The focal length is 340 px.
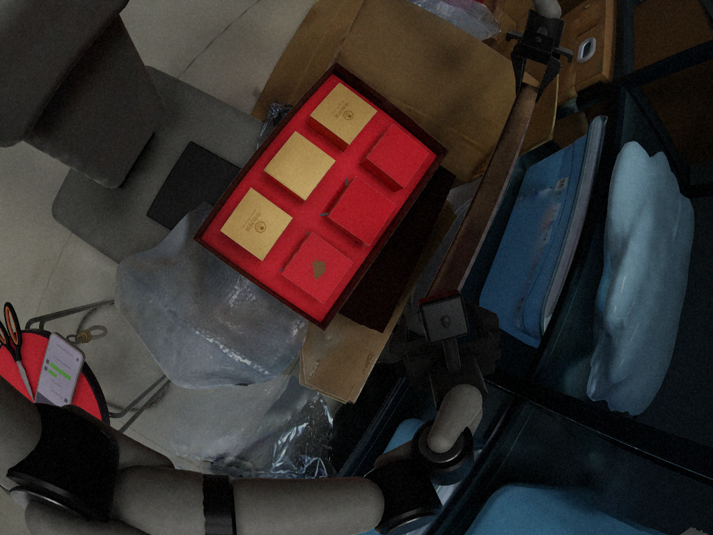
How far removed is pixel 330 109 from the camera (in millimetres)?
498

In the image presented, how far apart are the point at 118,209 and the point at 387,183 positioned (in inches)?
23.87

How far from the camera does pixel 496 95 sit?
629 mm

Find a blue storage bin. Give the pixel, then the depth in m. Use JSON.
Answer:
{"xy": [530, 281], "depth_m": 0.547}

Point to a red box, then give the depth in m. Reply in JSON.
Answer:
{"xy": [315, 263], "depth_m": 0.511}

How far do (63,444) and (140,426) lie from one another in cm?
90.8

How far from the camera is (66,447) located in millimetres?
130

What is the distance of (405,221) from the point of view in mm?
618

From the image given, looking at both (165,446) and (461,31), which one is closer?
(461,31)

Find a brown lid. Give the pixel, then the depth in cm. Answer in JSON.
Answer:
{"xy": [479, 226], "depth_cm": 38.3}

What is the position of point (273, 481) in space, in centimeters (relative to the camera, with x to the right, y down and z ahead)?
(-6.5, 16.7, 22.1)

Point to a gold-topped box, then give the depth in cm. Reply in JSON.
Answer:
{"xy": [261, 226], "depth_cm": 48.8}

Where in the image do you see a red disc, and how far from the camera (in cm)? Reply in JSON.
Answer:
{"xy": [92, 395], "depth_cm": 41.2}

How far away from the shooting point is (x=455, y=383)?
31.1 centimetres

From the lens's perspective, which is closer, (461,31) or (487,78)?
(461,31)

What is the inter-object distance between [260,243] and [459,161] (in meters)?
0.539

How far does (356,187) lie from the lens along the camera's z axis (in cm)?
51.8

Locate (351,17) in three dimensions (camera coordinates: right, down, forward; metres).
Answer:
(-0.013, -0.707, 0.764)

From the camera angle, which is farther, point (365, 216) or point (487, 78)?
point (487, 78)

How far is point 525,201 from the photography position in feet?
2.249

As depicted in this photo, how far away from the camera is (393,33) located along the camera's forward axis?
56.7 centimetres

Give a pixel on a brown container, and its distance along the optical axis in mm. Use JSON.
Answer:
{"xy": [375, 95], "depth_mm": 541}

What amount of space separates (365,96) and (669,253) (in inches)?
22.87
